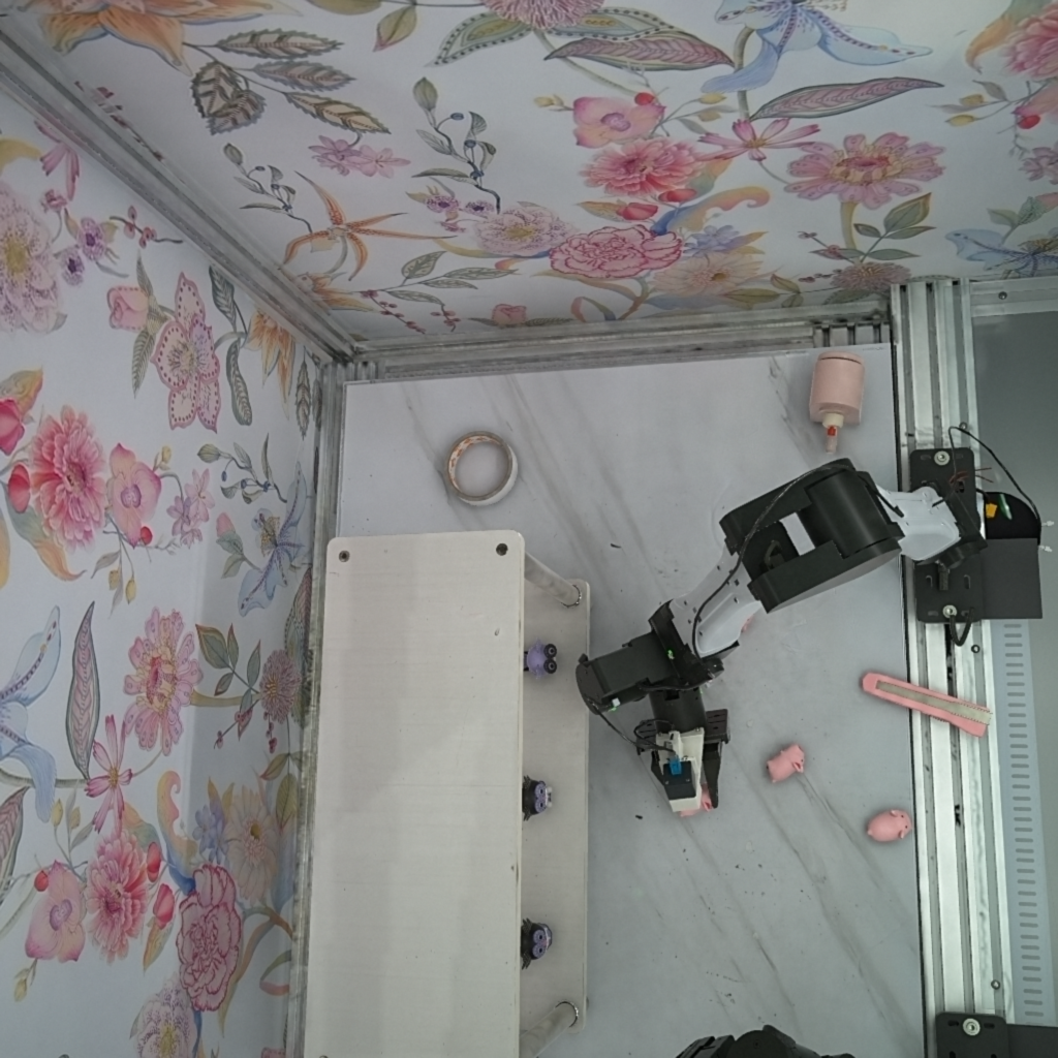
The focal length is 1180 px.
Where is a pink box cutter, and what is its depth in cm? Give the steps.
Position in the image: (924, 701)
Edge pixels: (861, 682), (989, 724)
Apparent size = sqrt((989 - 861)**2 + (724 - 682)**2) = 135 px
Real size ~ 14.0 cm
Distance = focal length * real size / apparent size = 1180 * 14.0 / 135 = 122.4 cm
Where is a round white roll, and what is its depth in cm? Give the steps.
Position in the image: (495, 438)
Edge pixels: (454, 442), (507, 494)
Apparent size = sqrt((507 - 454)**2 + (494 - 442)**2) = 74 px
Real size ~ 9.5 cm
Distance = focal length * real size / apparent size = 1180 * 9.5 / 74 = 151.5 cm
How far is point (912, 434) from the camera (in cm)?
138.3
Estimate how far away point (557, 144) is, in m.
1.129
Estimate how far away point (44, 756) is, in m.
1.052
